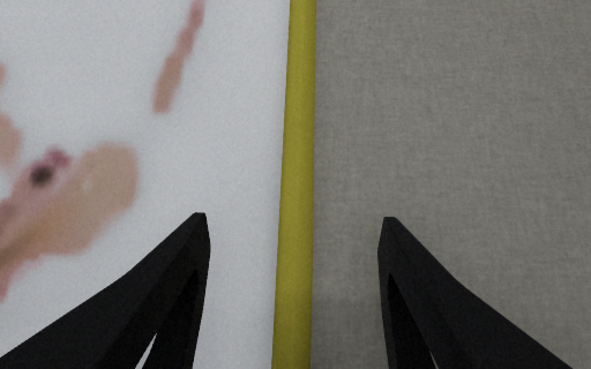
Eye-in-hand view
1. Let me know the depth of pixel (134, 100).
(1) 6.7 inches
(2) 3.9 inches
1
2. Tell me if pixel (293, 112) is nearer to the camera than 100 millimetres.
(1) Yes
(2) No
2
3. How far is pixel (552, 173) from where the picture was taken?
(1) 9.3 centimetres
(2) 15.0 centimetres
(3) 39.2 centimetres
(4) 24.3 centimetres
2
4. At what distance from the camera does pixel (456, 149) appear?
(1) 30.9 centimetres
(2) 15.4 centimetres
2
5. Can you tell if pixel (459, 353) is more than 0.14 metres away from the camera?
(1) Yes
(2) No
2
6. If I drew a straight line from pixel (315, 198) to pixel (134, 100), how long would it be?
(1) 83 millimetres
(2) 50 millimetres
1
